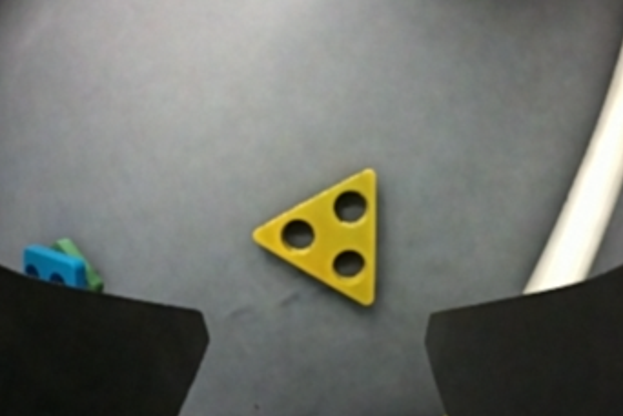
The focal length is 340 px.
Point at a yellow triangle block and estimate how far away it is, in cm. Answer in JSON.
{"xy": [334, 243], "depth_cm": 12.2}
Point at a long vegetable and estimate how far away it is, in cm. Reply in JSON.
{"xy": [596, 201], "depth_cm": 10.8}
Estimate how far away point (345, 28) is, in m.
0.115
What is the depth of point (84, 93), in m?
0.117
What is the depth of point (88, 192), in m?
0.125
